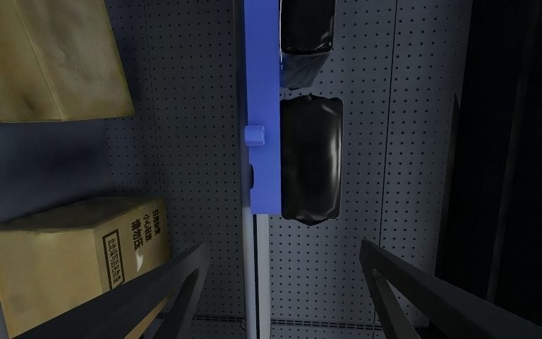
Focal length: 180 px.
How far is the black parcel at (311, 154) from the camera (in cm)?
17.2
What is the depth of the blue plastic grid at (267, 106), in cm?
16.3
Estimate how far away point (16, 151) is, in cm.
32.9
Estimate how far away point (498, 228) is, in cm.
35.9
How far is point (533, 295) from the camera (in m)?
0.319
